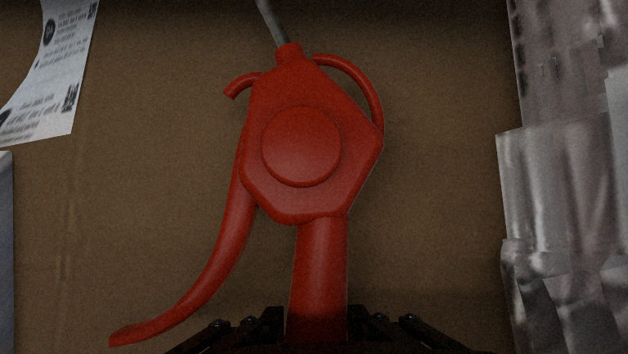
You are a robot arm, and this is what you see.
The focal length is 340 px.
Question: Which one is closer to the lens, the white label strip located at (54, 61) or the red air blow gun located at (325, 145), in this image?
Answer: the red air blow gun

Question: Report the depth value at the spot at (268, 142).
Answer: around 0.128m

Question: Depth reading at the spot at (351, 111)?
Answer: around 0.134m

